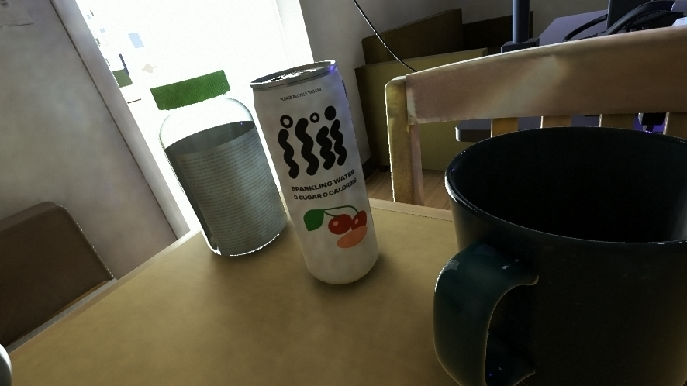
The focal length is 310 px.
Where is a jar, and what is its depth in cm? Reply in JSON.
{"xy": [225, 205], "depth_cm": 25.9}
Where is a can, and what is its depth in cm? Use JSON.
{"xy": [316, 97], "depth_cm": 16.9}
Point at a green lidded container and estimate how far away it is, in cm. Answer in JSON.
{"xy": [196, 94], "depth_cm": 23.5}
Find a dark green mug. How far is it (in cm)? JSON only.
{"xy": [624, 316], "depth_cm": 10.6}
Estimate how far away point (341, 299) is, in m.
0.22
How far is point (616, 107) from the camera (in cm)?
27.9
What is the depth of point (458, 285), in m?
0.11
